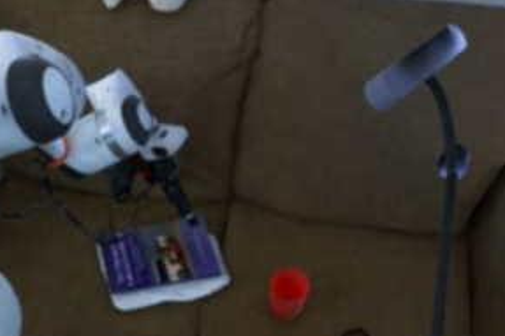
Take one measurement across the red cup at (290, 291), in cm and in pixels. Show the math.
True size ≈ 9.9 cm
Endpoints: (290, 267), (290, 318)
Size in the image = 318 - 267 = 51 px
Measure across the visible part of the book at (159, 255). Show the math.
True size ≈ 22.4 cm
Endpoints: (104, 266), (210, 246)
Size in the image = √((210 - 104)² + (266 - 246)²) = 108 px
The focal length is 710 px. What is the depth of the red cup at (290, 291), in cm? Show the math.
Depth = focal length · true size / size in the image = 710 · 9.9 / 51 = 137.8 cm
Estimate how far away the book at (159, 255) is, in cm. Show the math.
Depth = focal length · true size / size in the image = 710 · 22.4 / 108 = 147.3 cm
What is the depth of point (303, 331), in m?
1.384
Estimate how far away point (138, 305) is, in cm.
137.2
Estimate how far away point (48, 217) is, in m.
1.510
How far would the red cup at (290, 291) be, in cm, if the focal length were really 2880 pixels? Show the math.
Depth = focal length · true size / size in the image = 2880 · 9.9 / 51 = 559.1 cm
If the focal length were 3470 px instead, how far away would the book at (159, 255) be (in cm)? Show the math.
Depth = focal length · true size / size in the image = 3470 · 22.4 / 108 = 719.7 cm
